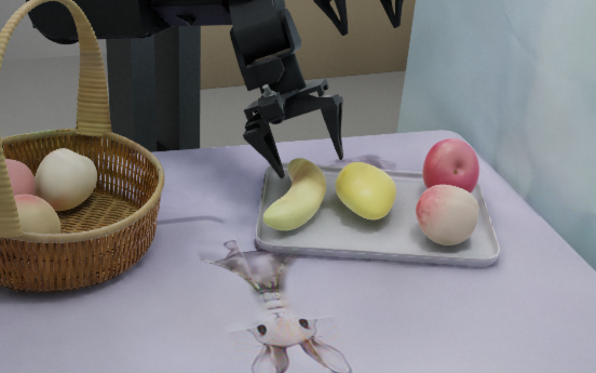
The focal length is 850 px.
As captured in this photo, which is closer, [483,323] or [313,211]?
[483,323]

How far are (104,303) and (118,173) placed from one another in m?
0.221

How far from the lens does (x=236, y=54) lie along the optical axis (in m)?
1.044

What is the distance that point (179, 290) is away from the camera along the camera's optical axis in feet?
3.139

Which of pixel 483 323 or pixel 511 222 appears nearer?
pixel 483 323

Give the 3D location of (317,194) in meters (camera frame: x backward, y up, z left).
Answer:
(-1.085, -0.010, -0.026)

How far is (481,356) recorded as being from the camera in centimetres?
88.5

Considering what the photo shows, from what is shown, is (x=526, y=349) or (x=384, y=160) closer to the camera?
(x=526, y=349)

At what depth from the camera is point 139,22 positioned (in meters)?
1.073

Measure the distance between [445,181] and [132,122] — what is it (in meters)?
0.597

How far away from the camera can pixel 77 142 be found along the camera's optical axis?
110.0 centimetres

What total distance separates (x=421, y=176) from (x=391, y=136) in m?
0.144

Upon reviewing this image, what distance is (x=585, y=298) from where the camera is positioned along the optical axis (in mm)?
982

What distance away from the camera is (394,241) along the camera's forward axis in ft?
3.481

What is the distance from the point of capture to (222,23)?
1.105 meters

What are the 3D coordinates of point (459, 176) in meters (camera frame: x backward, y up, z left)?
(-1.107, 0.013, -0.212)

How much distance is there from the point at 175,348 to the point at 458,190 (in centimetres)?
39.3

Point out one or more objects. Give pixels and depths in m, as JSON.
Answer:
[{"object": "yellow mango", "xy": [354, 185], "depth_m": 1.069}, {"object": "cream round fruit", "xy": [61, 173], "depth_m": 1.033}, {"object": "curved fruit", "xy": [285, 210], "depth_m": 1.039}, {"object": "woven wicker basket", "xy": [59, 274], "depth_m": 0.919}, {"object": "speckled peach", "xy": [445, 220], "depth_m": 1.020}]
